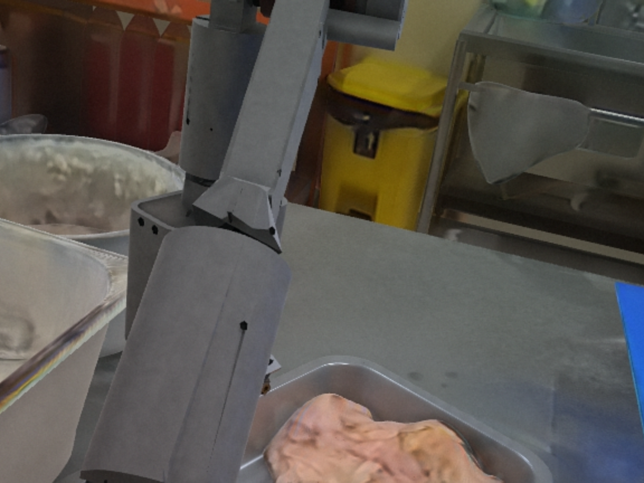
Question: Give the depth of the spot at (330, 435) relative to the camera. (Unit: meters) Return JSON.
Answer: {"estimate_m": 0.682}

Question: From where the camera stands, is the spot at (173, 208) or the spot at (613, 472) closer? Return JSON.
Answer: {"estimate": "spot at (173, 208)"}

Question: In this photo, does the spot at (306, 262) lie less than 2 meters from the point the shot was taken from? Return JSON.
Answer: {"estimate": true}

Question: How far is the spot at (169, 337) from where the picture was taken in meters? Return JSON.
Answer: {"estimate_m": 0.313}

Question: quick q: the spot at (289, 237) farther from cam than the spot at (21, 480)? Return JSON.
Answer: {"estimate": true}

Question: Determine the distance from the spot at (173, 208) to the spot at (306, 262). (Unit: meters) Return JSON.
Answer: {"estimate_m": 0.532}

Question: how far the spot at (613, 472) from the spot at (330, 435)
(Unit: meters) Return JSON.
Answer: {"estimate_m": 0.235}

